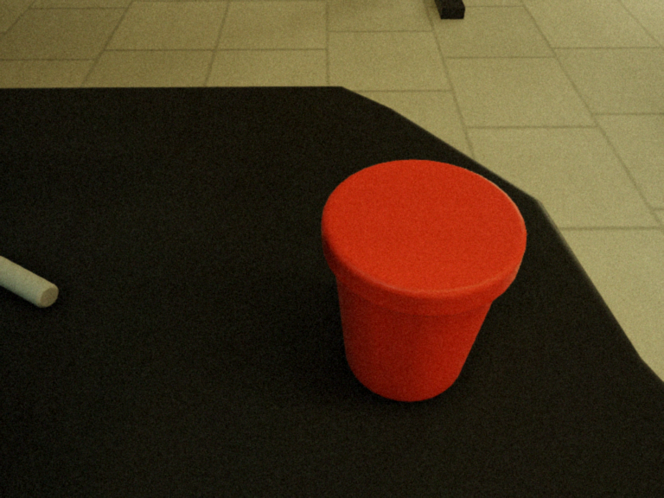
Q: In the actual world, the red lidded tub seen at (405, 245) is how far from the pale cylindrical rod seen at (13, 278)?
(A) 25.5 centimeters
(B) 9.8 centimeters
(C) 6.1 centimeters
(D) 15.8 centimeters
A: (D)
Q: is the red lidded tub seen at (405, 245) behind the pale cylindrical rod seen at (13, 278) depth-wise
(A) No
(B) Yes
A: (A)
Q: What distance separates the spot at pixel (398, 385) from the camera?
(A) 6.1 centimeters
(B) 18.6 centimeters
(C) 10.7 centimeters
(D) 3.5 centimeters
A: (B)
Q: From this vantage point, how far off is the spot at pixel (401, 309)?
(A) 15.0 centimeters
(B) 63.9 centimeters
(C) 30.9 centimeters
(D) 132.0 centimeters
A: (A)
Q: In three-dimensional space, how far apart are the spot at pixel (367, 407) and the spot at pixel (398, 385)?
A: 1.6 centimeters
